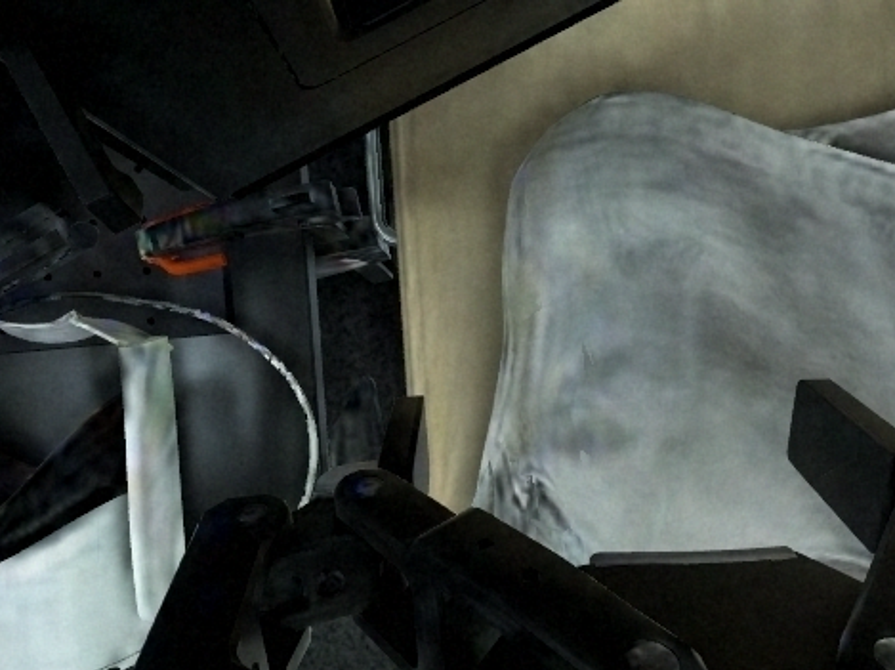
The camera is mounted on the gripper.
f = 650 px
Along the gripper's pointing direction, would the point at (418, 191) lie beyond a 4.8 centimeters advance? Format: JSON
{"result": true}
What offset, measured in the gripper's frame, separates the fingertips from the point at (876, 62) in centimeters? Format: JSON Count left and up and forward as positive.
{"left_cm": -10.3, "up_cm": 8.3, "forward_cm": 8.6}
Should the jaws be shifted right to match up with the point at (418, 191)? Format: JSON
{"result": false}
